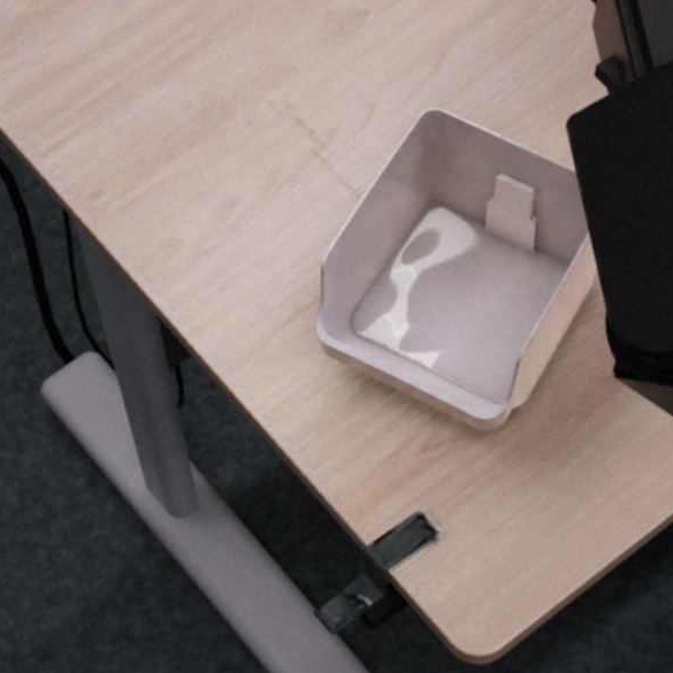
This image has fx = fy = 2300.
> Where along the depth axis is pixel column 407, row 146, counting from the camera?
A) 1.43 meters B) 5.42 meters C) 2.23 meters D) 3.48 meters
A) 1.43 meters
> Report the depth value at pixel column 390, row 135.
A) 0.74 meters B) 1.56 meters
B) 1.56 meters
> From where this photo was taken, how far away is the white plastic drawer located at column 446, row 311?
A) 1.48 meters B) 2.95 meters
A) 1.48 meters
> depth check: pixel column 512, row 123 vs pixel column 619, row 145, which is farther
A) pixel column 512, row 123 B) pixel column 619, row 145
A) pixel column 512, row 123
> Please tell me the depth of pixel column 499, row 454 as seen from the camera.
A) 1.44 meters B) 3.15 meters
A) 1.44 meters
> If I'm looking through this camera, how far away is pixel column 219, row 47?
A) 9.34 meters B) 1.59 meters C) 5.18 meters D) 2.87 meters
B) 1.59 meters
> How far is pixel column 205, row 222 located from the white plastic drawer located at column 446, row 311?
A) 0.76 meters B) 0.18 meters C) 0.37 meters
B) 0.18 meters
